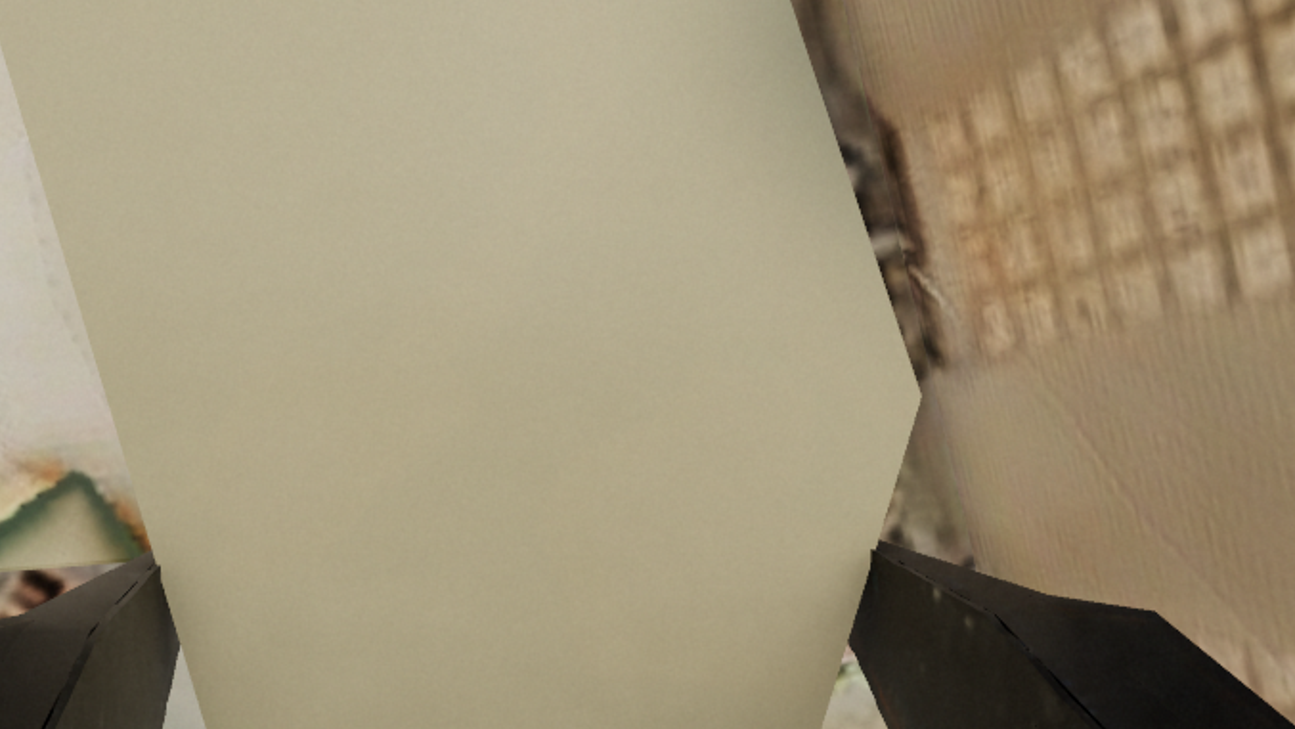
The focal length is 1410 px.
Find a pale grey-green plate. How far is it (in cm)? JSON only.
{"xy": [517, 597], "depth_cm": 12.2}
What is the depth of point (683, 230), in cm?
11.7
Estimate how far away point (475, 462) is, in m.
0.12
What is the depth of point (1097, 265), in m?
0.28
